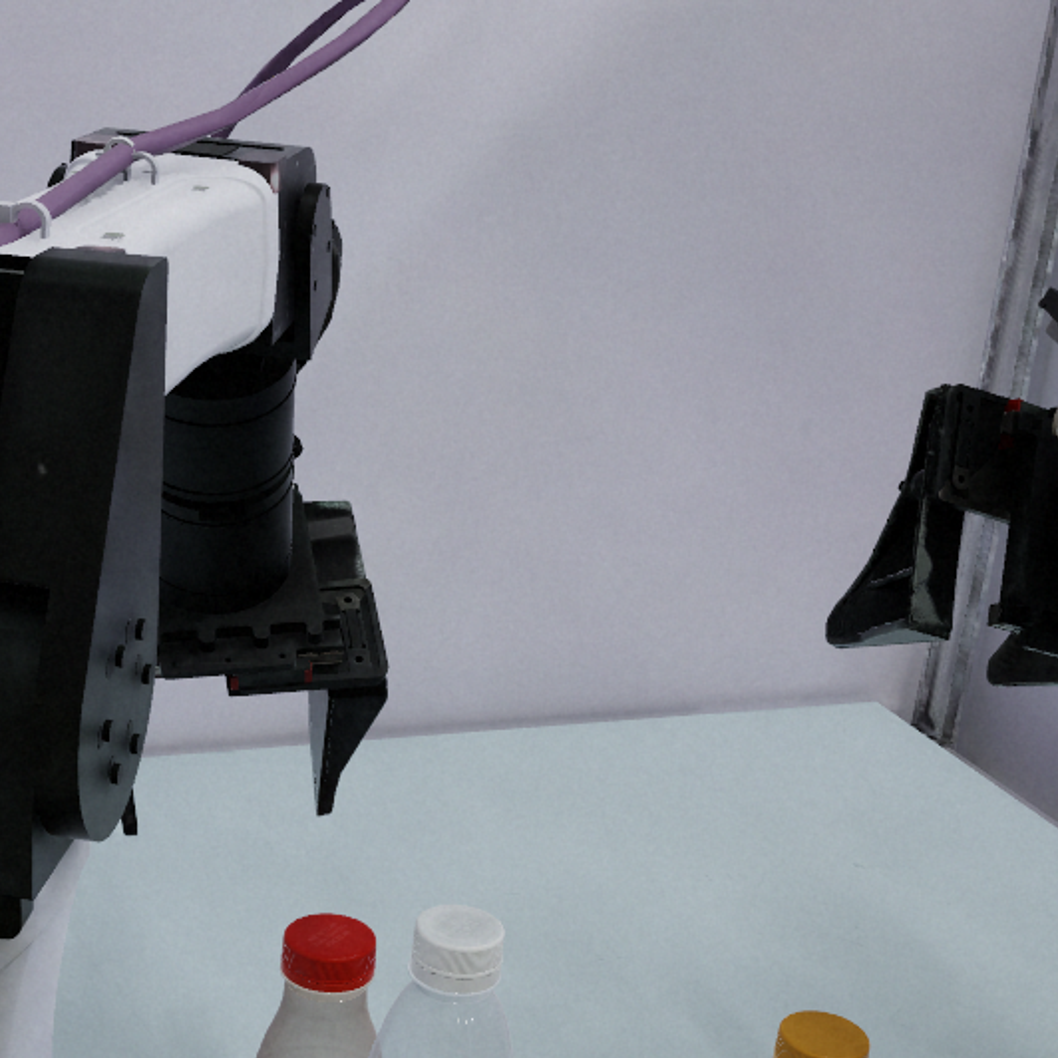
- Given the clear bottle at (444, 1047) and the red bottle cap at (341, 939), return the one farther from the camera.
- the red bottle cap
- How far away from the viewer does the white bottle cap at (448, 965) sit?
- 69.6 centimeters
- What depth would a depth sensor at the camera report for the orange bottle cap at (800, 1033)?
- 86.6 centimeters
